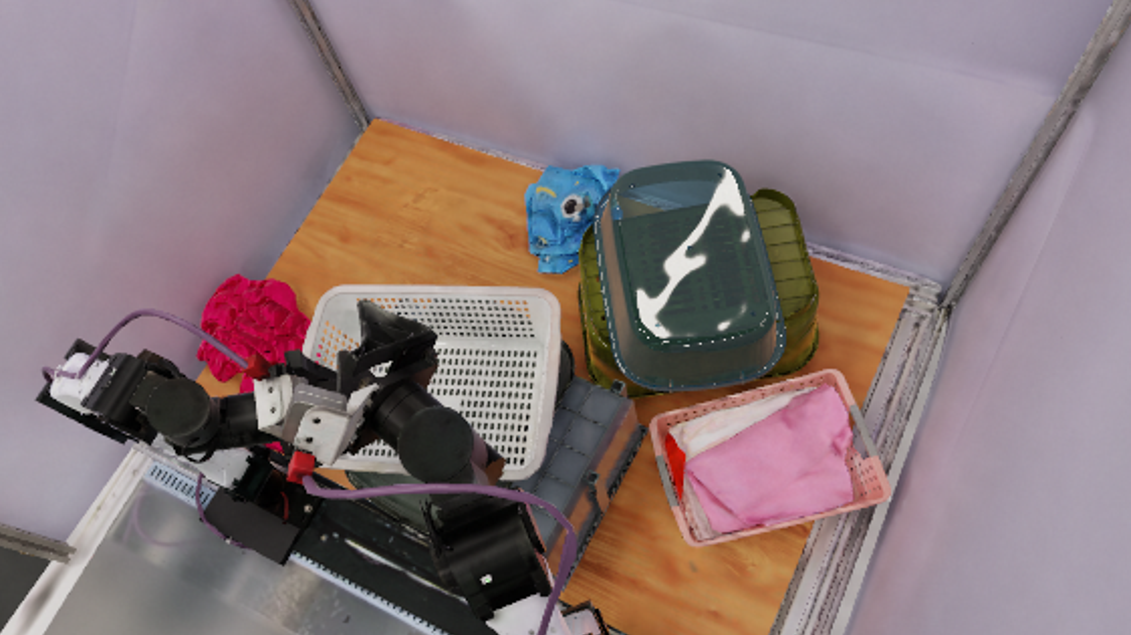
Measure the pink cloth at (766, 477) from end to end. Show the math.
Real span: about 24.1 cm
Edges: (703, 509), (852, 435)
Apparent span = sqrt((852 - 703)^2 + (509 - 435)^2) = 166 px
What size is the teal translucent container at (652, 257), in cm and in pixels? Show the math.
Real span: about 34.3 cm
Edges: (666, 163), (707, 388)
Apparent span = sqrt((707 - 666)^2 + (388 - 163)^2) = 229 px
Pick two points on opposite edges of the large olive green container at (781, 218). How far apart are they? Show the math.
Real span: about 28.9 cm
Edges: (783, 193), (787, 376)
Apparent span = sqrt((787 - 783)^2 + (376 - 193)^2) = 183 px
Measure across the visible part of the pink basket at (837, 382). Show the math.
Real span: about 30.2 cm
Edges: (663, 487), (868, 432)
Apparent span = sqrt((868 - 663)^2 + (487 - 432)^2) = 212 px
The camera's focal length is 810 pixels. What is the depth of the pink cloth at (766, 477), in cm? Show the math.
Depth = focal length * real span / apparent span = 810 * 24.1 / 166 = 117.6 cm
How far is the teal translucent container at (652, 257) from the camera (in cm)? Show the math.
Depth = focal length * real span / apparent span = 810 * 34.3 / 229 = 121.3 cm
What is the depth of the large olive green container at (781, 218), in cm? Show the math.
Depth = focal length * real span / apparent span = 810 * 28.9 / 183 = 127.9 cm
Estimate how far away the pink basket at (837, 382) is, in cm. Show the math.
Depth = focal length * real span / apparent span = 810 * 30.2 / 212 = 115.4 cm
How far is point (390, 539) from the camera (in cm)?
132.2
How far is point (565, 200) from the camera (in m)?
1.47
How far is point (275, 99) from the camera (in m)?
1.52
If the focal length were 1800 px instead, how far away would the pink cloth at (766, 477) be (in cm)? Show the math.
Depth = focal length * real span / apparent span = 1800 * 24.1 / 166 = 261.3 cm
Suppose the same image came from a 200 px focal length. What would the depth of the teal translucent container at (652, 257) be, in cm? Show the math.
Depth = focal length * real span / apparent span = 200 * 34.3 / 229 = 30.0 cm
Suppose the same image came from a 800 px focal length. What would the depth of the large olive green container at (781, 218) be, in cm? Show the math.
Depth = focal length * real span / apparent span = 800 * 28.9 / 183 = 126.3 cm
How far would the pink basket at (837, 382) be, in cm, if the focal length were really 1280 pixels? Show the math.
Depth = focal length * real span / apparent span = 1280 * 30.2 / 212 = 182.3 cm
